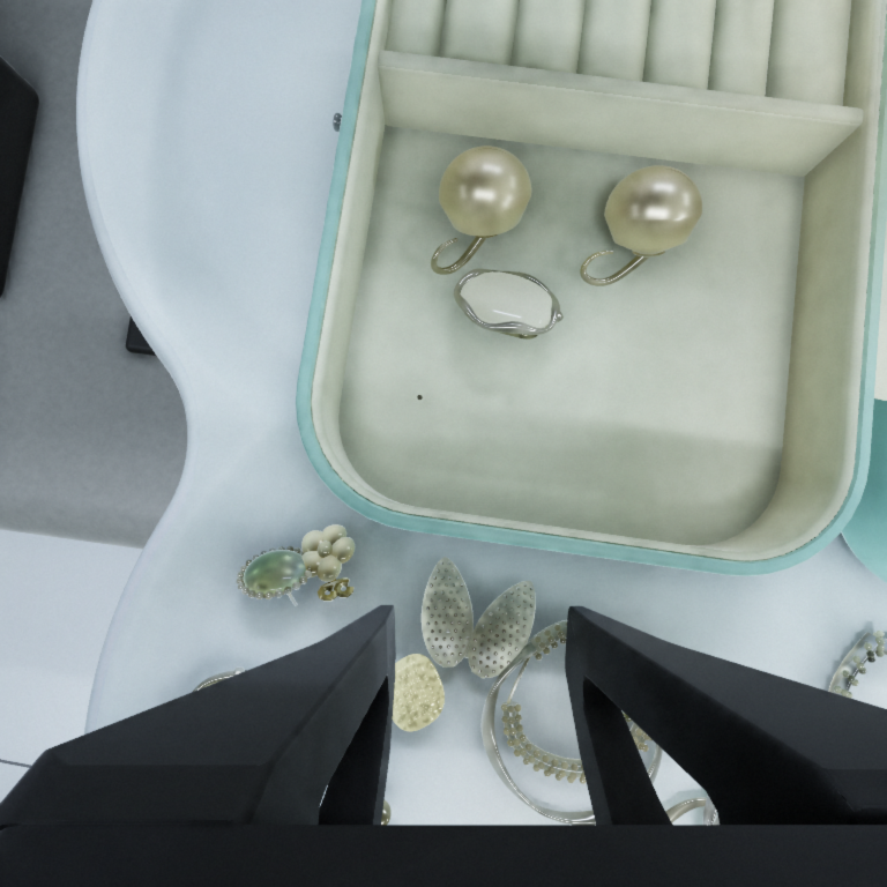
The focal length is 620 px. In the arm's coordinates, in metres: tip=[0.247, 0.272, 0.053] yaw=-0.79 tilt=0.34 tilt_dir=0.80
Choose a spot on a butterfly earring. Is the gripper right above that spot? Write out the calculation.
Butterfly earring: pixel (499, 624)
Where the gripper would land: (475, 614)
Gap right in the picture ≈ 0.005 m
Gap up in the picture ≈ -0.001 m
Picture right, in the arm's axes = (cos(yaw), sin(yaw)) = (cos(-0.79), sin(-0.79)) = (0.704, -0.710)
Picture up, in the arm's axes = (-sin(yaw), cos(yaw)) = (0.710, 0.704)
Move = gap right × picture right + gap up × picture up = 0.005 × (0.704, -0.710) + (-0.001) × (0.710, 0.704) = (0.003, -0.004) m
Target = tip + move = (0.247, 0.272) + (0.003, -0.004) = (0.250, 0.268) m
Distance to move = √(0.003² + (-0.004)²) = 0.005 m
Lined up (within 0.02 m)? 0.005 < 0.02, so yes
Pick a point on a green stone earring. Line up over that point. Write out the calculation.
Green stone earring: pixel (265, 576)
Where the gripper would land: (475, 614)
Gap right in the picture ≈ -0.045 m
Gap up in the picture ≈ 0.010 m
Picture right, in the arm's axes = (cos(yaw), sin(yaw)) = (cos(-0.79), sin(-0.79)) = (0.704, -0.710)
Picture up, in the arm's axes = (-sin(yaw), cos(yaw)) = (0.710, 0.704)
Move = gap right × picture right + gap up × picture up = -0.045 × (0.704, -0.710) + 0.010 × (0.710, 0.704) = (-0.025, 0.039) m
Target = tip + move = (0.247, 0.272) + (-0.025, 0.039) = (0.222, 0.311) m
Distance to move = √((-0.025)² + 0.039²) = 0.046 m
Lined up to begin with (within 0.02 m)? 0.046 ≥ 0.02, so no
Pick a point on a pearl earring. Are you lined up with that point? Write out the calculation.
Pearl earring: pixel (489, 209)
Where the gripper would land: (475, 614)
Gap right in the picture ≈ 0.002 m
Gap up in the picture ≈ 0.085 m
Picture right, in the arm's axes = (cos(yaw), sin(yaw)) = (cos(-0.79), sin(-0.79)) = (0.704, -0.710)
Picture up, in the arm's axes = (-sin(yaw), cos(yaw)) = (0.710, 0.704)
Move = gap right × picture right + gap up × picture up = 0.002 × (0.704, -0.710) + 0.085 × (0.710, 0.704) = (0.062, 0.058) m
Target = tip + move = (0.247, 0.272) + (0.062, 0.058) = (0.309, 0.330) m
Distance to move = √(0.062² + 0.058²) = 0.085 m
Lined up (within 0.02 m)? 0.085 ≥ 0.02, so no
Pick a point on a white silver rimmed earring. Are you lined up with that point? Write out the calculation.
White silver rimmed earring: pixel (489, 300)
Where the gripper would land: (475, 614)
Gap right in the picture ≈ 0.003 m
Gap up in the picture ≈ 0.068 m
Picture right, in the arm's axes = (cos(yaw), sin(yaw)) = (cos(-0.79), sin(-0.79)) = (0.704, -0.710)
Picture up, in the arm's axes = (-sin(yaw), cos(yaw)) = (0.710, 0.704)
Move = gap right × picture right + gap up × picture up = 0.003 × (0.704, -0.710) + 0.068 × (0.710, 0.704) = (0.050, 0.046) m
Target = tip + move = (0.247, 0.272) + (0.050, 0.046) = (0.297, 0.318) m
Distance to move = √(0.050² + 0.046²) = 0.068 m
Lined up (within 0.02 m)? 0.068 ≥ 0.02, so no
